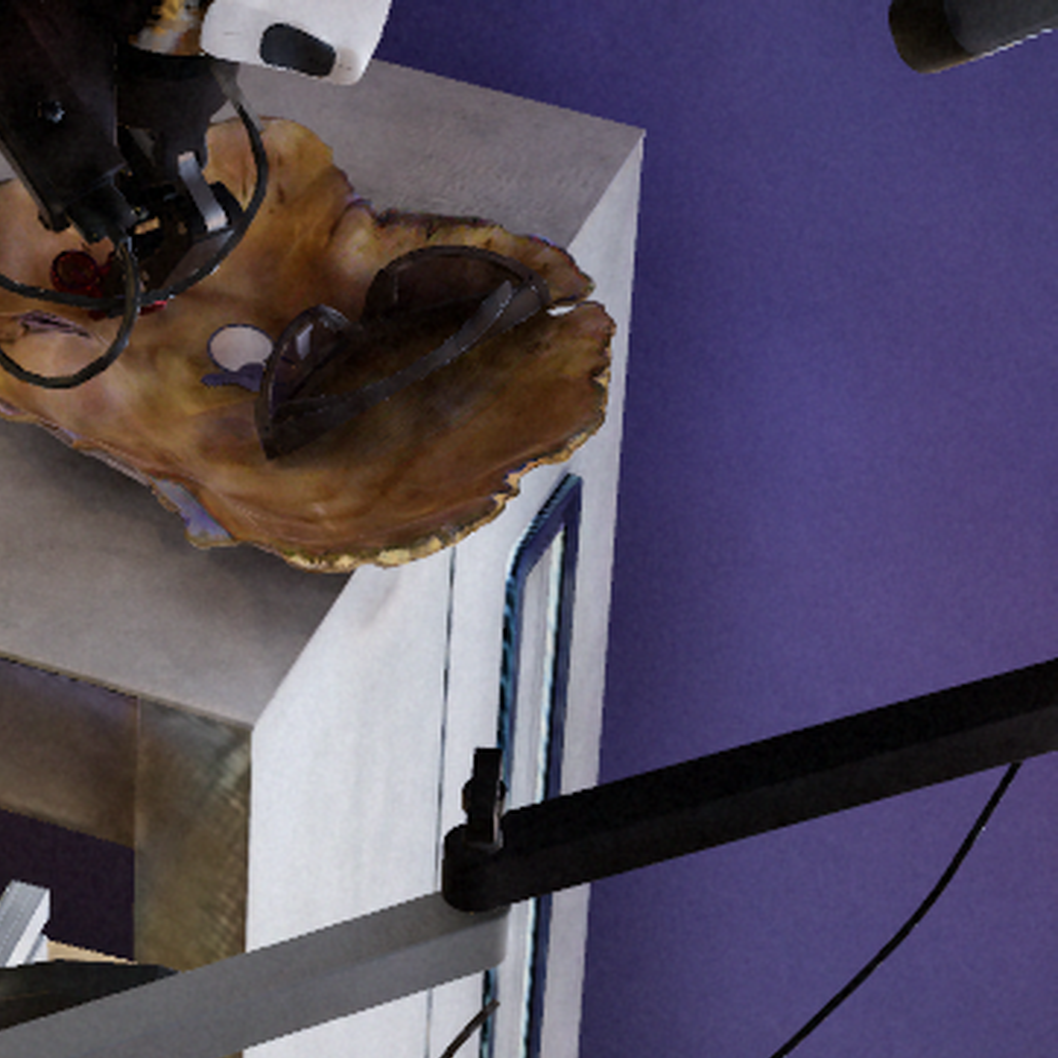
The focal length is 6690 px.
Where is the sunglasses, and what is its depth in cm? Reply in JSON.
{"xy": [398, 293], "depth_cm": 279.2}
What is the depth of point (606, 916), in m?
3.32
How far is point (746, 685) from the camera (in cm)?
318.7
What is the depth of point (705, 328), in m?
3.06
